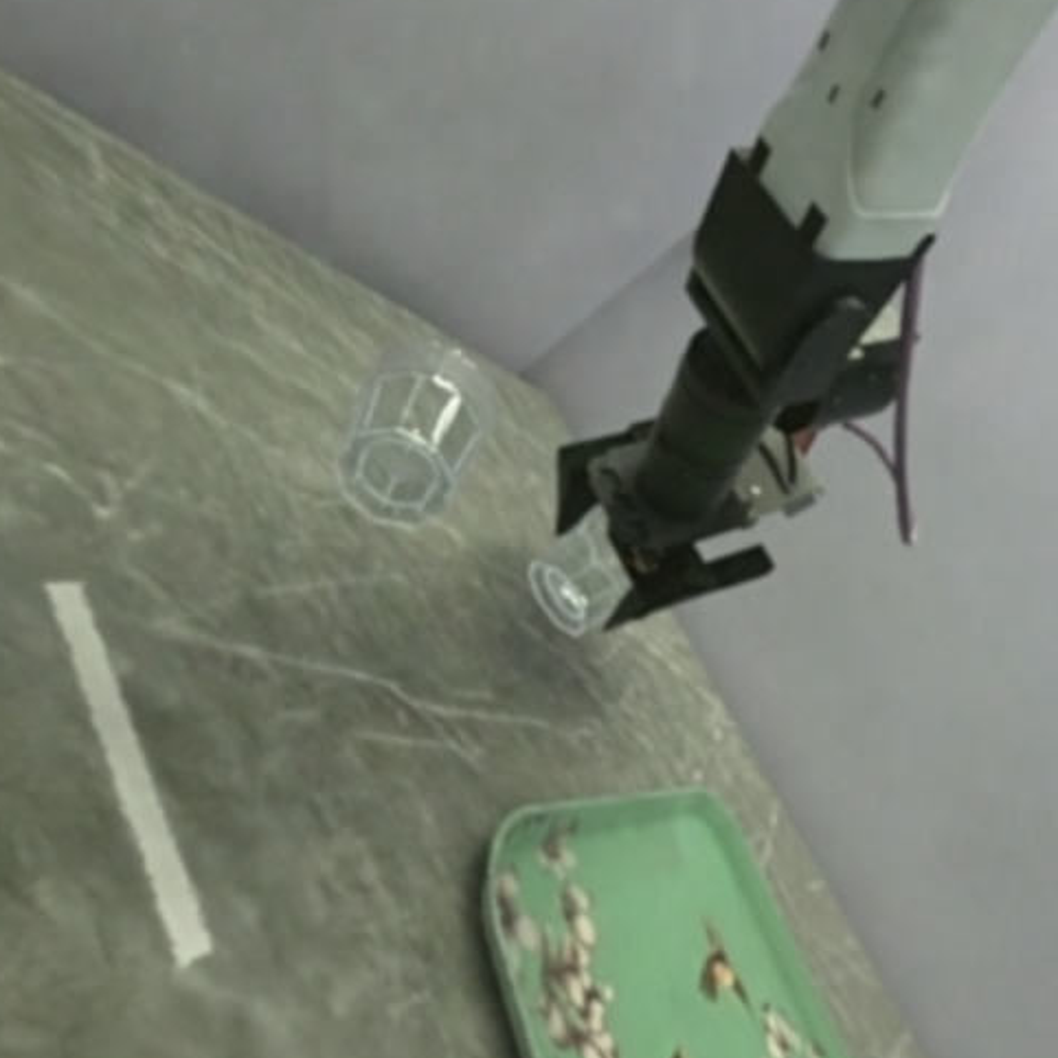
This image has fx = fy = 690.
How long is the clear glass near (424, 426) from one end to the other?
Options: 0.11 m | 0.03 m | 0.05 m
0.11 m
